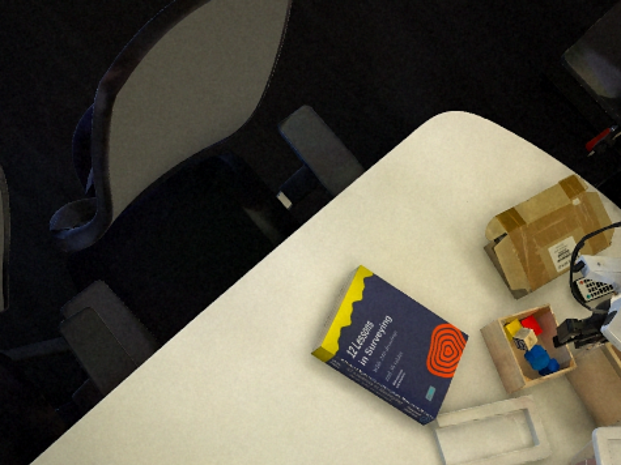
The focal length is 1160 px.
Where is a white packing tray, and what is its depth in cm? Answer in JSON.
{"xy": [462, 449], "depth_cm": 204.5}
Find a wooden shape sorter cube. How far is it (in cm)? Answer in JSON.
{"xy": [598, 371], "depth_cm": 215.6}
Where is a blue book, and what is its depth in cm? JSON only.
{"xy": [360, 323], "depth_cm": 201.7}
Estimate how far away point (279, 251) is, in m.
2.059
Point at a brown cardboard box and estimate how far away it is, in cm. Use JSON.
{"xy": [552, 217], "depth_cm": 228.4}
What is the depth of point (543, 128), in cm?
354.5
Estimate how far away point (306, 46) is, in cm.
326.7
